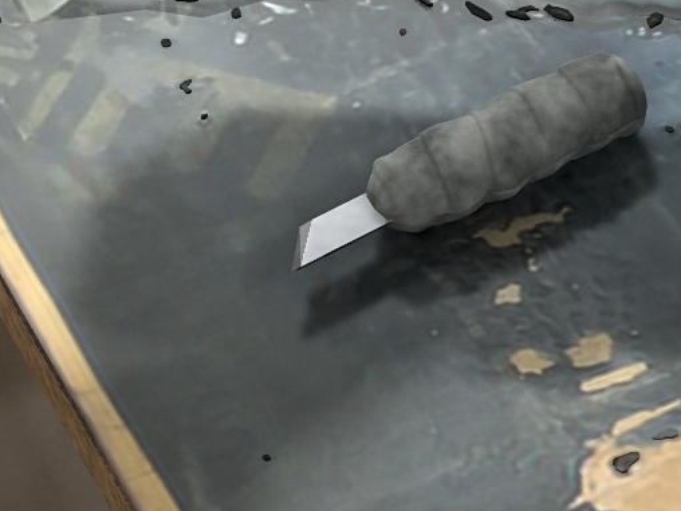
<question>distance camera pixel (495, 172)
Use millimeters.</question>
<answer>881 mm</answer>
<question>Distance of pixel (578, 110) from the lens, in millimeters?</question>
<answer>890 mm</answer>
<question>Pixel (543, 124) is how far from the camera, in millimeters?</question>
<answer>887 mm</answer>
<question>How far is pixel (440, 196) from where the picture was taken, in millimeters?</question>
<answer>878 mm</answer>
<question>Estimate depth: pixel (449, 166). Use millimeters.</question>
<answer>878 mm</answer>
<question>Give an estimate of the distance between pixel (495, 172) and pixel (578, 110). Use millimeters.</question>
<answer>27 mm</answer>
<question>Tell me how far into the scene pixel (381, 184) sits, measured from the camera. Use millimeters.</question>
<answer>879 mm</answer>
